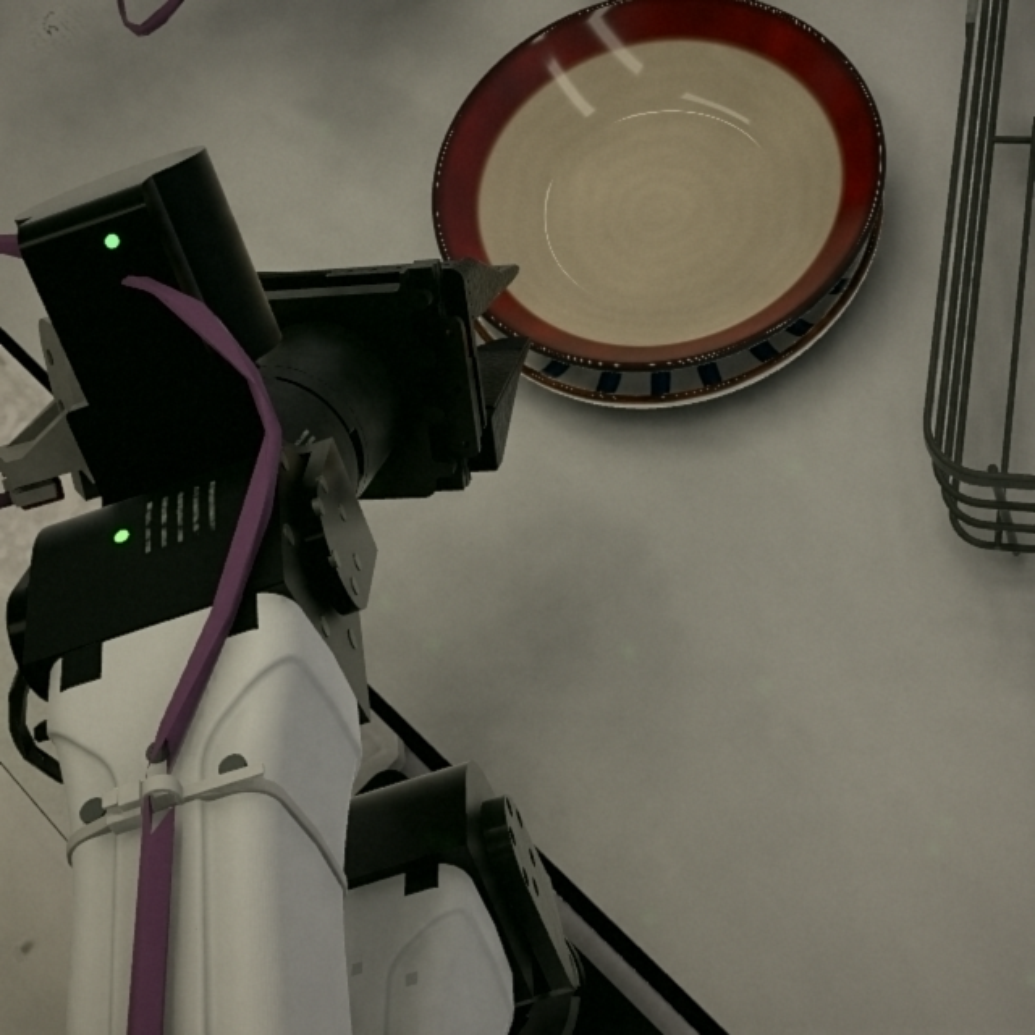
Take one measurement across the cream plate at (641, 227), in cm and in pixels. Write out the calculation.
True size ≈ 20.2 cm
Edge pixels: (432, 186), (884, 186)
Size in the image = 884 - 432 = 452 px
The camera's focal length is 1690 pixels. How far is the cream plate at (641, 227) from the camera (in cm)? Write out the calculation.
Distance = focal length · true size / size in the image = 1690 · 20.2 / 452 = 75.5 cm
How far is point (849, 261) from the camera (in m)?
0.712
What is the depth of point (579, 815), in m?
0.681
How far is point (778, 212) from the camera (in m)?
0.765
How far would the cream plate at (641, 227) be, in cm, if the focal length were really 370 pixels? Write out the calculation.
Distance = focal length · true size / size in the image = 370 · 20.2 / 452 = 16.5 cm
